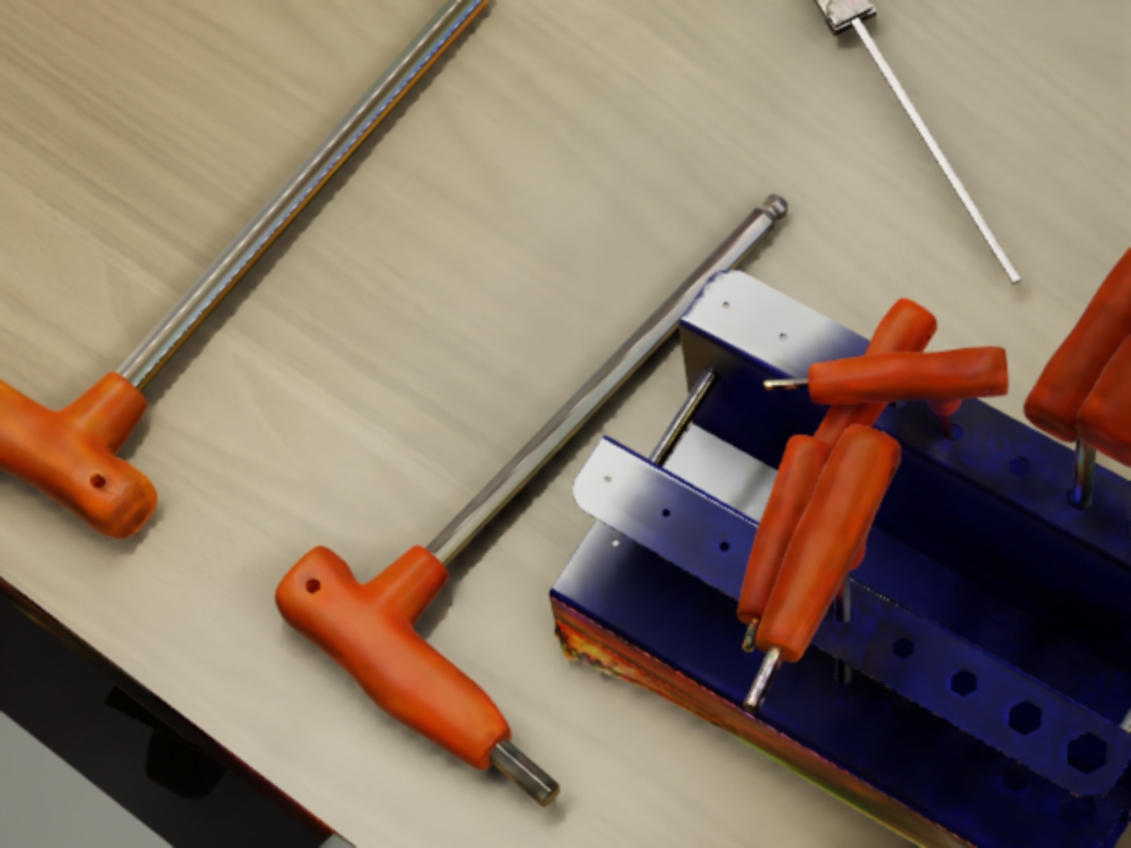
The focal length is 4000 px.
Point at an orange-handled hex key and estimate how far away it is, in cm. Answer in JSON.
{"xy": [872, 465], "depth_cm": 114.6}
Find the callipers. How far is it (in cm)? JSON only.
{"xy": [838, 11], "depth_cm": 136.3}
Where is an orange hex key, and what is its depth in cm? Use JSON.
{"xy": [382, 628], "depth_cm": 128.1}
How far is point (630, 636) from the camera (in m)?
1.261
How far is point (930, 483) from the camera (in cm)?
124.0
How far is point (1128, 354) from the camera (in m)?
1.082
